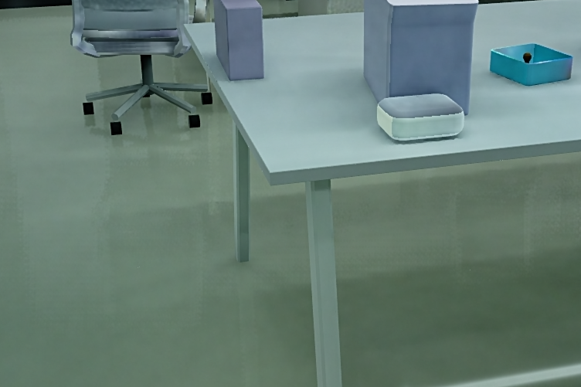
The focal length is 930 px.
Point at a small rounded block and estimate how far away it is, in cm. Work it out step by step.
Pixel: (437, 110)
Edge pixels: (377, 120), (463, 113)
Span in pixels = √((463 - 377)² + (120 - 113)²) = 86 px
True span ≈ 16.1 cm
Depth = focal length × true span / span in pixels = 930 × 16.1 / 86 = 174.1 cm
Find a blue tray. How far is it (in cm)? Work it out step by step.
Pixel: (548, 66)
Edge pixels: (489, 64), (572, 64)
Span in pixels = 572 - 489 = 83 px
True span ≈ 18.5 cm
Depth = focal length × true span / span in pixels = 930 × 18.5 / 83 = 207.3 cm
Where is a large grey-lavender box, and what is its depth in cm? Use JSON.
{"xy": [423, 46], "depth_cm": 179.2}
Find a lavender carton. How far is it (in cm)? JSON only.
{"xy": [246, 14], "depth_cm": 204.2}
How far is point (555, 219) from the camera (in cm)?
314.5
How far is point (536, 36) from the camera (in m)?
2.465
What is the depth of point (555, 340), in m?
2.448
